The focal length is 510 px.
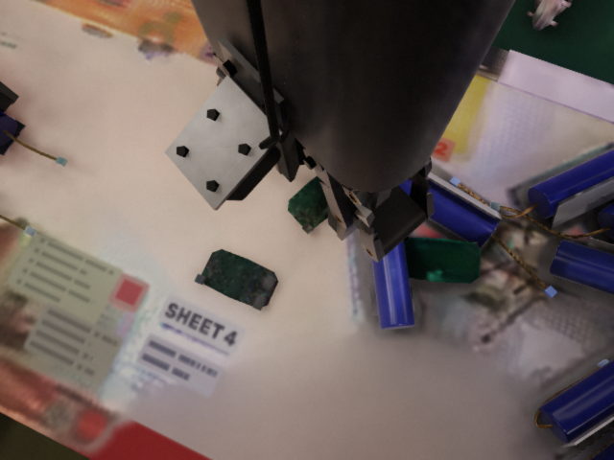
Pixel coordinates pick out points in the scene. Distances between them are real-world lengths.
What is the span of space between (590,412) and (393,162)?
196 mm

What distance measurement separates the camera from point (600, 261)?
261 mm

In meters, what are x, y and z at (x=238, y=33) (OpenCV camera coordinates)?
(-0.018, -0.052, 0.134)

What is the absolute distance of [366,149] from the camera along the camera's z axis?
0.128 m

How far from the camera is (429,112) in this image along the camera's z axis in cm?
11.1

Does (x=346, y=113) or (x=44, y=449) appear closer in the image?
(x=346, y=113)

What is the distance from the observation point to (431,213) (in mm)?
217

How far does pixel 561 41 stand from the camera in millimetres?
328

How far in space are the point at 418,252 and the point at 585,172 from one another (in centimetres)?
10.2

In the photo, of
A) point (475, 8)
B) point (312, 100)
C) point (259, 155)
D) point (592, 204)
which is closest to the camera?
point (475, 8)

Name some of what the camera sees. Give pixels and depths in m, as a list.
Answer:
- toy (546, 16): 0.306 m
- blue battery pack (588, 183): 0.280 m
- green circuit board (259, 290): 0.292 m

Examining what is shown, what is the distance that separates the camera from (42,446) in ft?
2.122

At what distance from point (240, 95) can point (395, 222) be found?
89mm

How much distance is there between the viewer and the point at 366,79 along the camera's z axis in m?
0.095

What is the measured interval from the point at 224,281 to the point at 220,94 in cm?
15.3

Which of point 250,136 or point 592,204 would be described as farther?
point 592,204

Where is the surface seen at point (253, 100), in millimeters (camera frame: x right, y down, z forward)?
(-16, -40, 157)

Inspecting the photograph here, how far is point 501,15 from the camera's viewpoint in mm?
90
